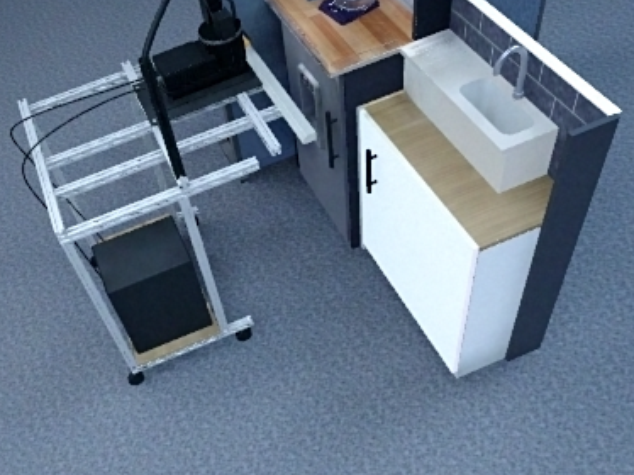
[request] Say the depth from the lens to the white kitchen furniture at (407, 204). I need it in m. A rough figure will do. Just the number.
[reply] 1.5
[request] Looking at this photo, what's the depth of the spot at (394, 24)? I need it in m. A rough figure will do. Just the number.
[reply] 1.6
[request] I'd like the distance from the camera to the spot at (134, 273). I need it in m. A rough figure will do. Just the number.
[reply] 1.5
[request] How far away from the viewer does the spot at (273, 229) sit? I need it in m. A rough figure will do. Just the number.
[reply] 2.0
